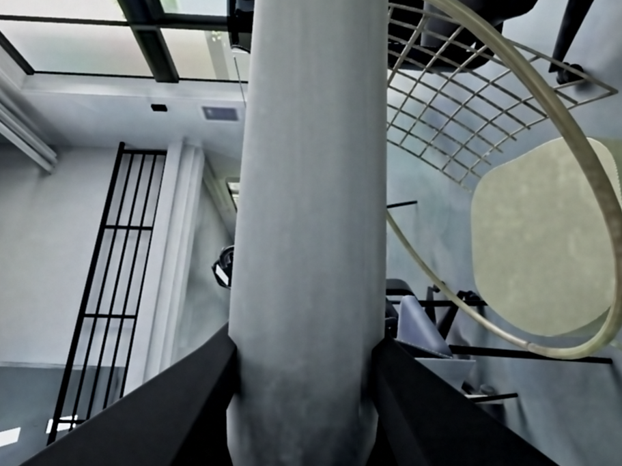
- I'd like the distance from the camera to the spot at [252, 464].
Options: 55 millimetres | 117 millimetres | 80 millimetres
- 80 millimetres
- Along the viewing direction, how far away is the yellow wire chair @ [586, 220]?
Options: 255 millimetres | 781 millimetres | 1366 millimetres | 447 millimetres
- 447 millimetres
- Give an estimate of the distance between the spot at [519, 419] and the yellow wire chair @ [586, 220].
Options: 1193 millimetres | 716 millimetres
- 1193 millimetres
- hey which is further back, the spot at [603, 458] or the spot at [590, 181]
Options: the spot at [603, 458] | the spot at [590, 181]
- the spot at [603, 458]
